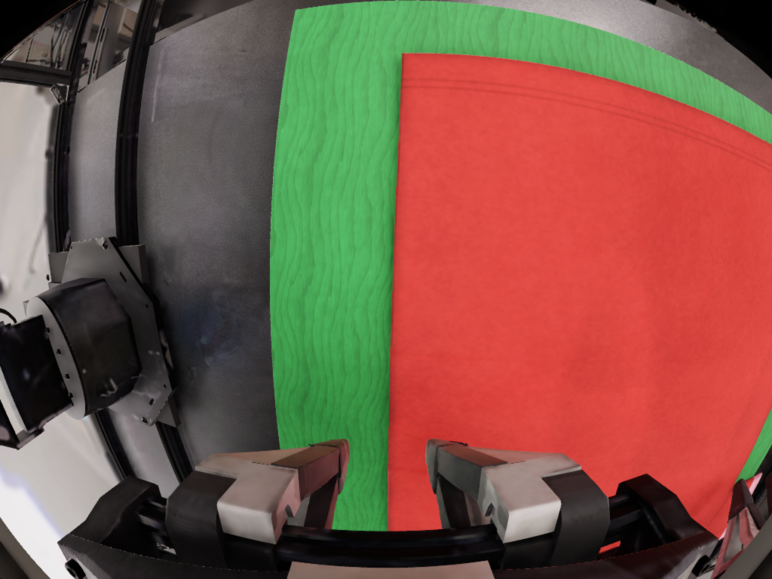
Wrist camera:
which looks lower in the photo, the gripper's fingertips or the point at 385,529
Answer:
The point at 385,529 is lower in the photo.
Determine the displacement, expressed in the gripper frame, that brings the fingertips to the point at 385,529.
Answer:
Travel 0.1 cm left, 9.8 cm down and 4.7 cm forward.
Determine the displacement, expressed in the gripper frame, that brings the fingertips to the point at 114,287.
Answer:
Travel 25.9 cm left, 7.4 cm up and 9.8 cm forward.
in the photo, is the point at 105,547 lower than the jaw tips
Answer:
Yes.
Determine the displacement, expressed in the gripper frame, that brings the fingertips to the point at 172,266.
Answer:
Travel 19.4 cm left, 9.2 cm up and 11.4 cm forward.
